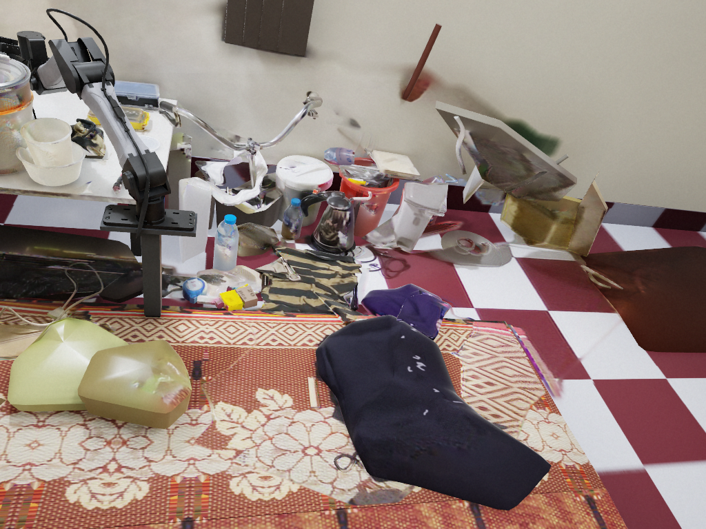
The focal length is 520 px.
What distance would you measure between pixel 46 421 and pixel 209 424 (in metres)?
0.35

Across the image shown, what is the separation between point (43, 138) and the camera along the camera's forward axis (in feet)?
4.20

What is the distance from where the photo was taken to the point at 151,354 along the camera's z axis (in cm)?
120.0

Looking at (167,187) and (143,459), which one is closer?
(143,459)

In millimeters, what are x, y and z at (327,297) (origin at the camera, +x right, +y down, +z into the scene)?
(-83, 105, 1654)

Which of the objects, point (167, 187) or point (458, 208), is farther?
point (458, 208)

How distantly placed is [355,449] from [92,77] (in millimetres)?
1056

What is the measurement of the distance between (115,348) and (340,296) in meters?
0.71

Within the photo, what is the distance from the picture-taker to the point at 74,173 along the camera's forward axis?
1285mm

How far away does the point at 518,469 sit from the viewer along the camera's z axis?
1.28 m

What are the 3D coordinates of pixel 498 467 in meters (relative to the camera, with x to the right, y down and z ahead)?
(0.355, 0.497, 1.264)

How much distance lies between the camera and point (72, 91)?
1.17 m

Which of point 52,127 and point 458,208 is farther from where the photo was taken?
point 458,208

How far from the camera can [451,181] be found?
2078mm

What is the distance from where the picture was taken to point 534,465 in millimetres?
1310

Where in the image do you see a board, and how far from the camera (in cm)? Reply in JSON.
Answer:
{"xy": [494, 156], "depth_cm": 181.6}

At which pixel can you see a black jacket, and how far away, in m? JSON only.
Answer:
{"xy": [398, 370], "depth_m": 1.377}

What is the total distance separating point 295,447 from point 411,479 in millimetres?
284

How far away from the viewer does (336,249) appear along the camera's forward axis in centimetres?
185.2
